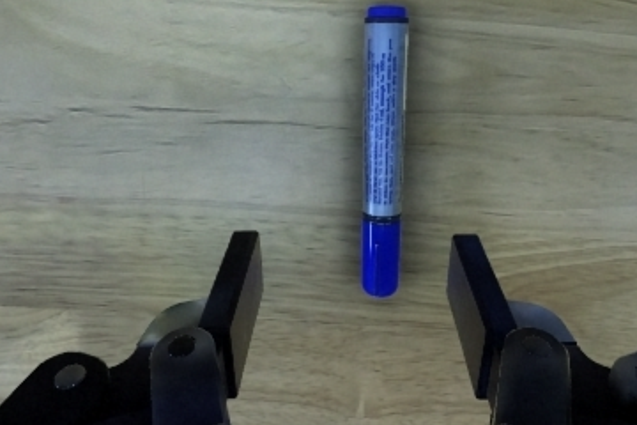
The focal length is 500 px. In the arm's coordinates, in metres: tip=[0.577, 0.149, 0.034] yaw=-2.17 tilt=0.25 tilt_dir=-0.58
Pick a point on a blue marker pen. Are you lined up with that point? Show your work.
Blue marker pen: at (377, 45)
Spot straight below the gripper: (351, 176)
Gap right in the image ≈ 0.011 m
Gap up in the image ≈ 0.060 m
Image right, in the arm's axes = (cos(yaw), sin(yaw)) = (cos(-2.17), sin(-2.17)) = (-0.564, -0.826)
Image up, in the arm's axes = (-sin(yaw), cos(yaw)) = (0.826, -0.564)
Move = gap right * image right + gap up * image up = 0.011 * (-0.564, -0.826) + 0.060 * (0.826, -0.564) = (0.043, -0.043) m
New position = tip + move = (0.577, 0.149) + (0.043, -0.043) = (0.620, 0.106) m
Distance to move = sqrt(0.043^2 + (-0.043)^2) = 0.061 m
Lined up (within 0.02 m)? 0.061 >= 0.02, so no
